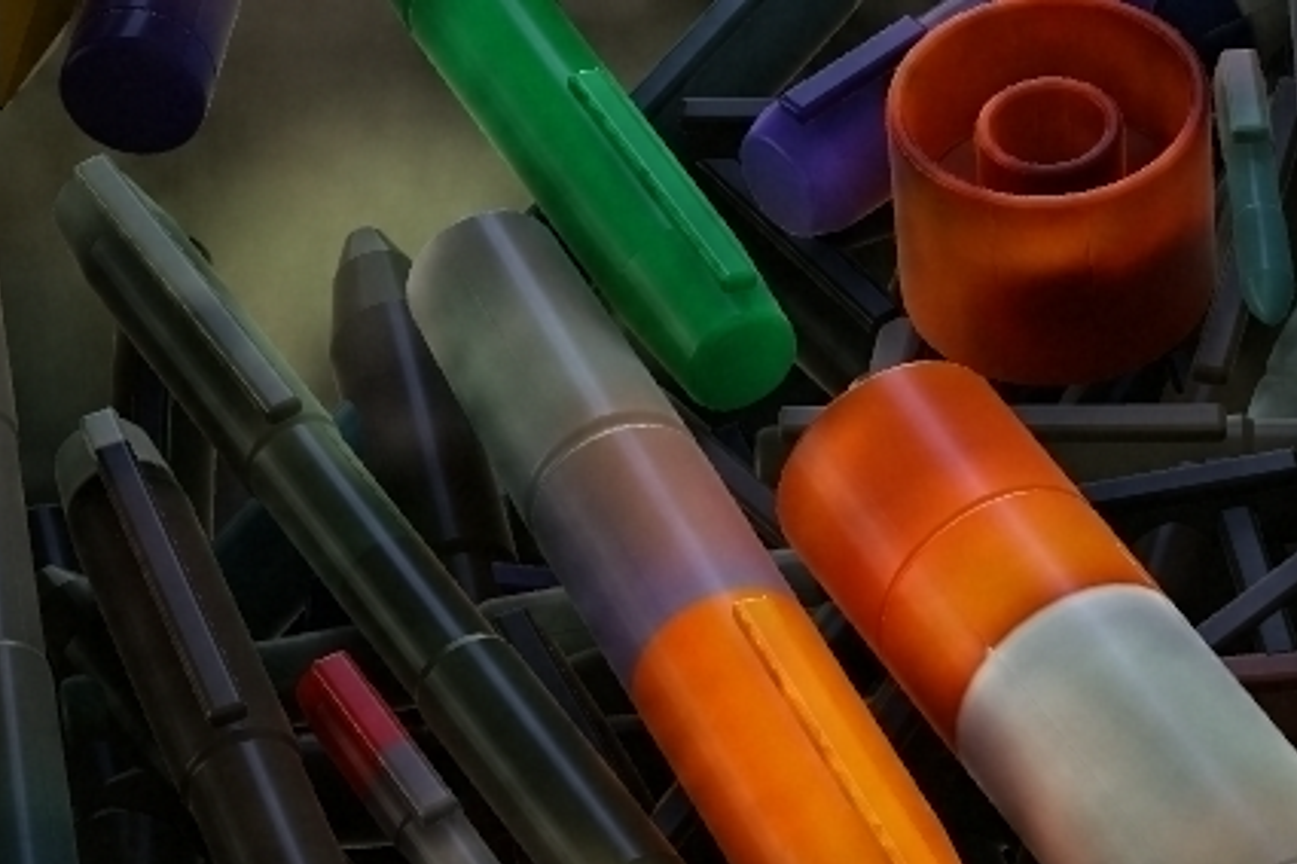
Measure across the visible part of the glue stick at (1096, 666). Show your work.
True span ≈ 2.0 cm
Endpoints: (970, 772), (1171, 604)
Span in pixels = √((1171 − 970)² + (772 − 604)²) = 262 px
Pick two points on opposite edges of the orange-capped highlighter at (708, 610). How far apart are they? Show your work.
True span ≈ 1.5 cm
Endpoints: (613, 668), (778, 568)
Span in pixels = √((778 − 613)² + (668 − 568)²) = 193 px
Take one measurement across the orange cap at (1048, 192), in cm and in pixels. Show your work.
True span ≈ 2.6 cm
Endpoints: (891, 192), (1213, 192)
Span in pixels = 1213 − 891 = 322 px
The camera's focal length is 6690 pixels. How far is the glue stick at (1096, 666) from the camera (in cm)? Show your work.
Distance = focal length × true span / span in pixels = 6690 × 2.0 / 262 = 51.1 cm
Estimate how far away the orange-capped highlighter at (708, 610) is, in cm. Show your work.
Distance = focal length × true span / span in pixels = 6690 × 1.5 / 193 = 52.0 cm
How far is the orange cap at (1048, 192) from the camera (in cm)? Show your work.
Distance = focal length × true span / span in pixels = 6690 × 2.6 / 322 = 54.0 cm
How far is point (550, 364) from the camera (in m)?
0.53
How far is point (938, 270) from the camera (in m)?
0.54
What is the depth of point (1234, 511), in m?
0.53
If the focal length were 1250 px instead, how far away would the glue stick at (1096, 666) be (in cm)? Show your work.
Distance = focal length × true span / span in pixels = 1250 × 2.0 / 262 = 9.5 cm
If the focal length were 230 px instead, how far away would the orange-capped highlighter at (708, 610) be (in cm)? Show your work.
Distance = focal length × true span / span in pixels = 230 × 1.5 / 193 = 1.8 cm
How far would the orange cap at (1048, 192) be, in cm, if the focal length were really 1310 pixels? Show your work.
Distance = focal length × true span / span in pixels = 1310 × 2.6 / 322 = 10.6 cm
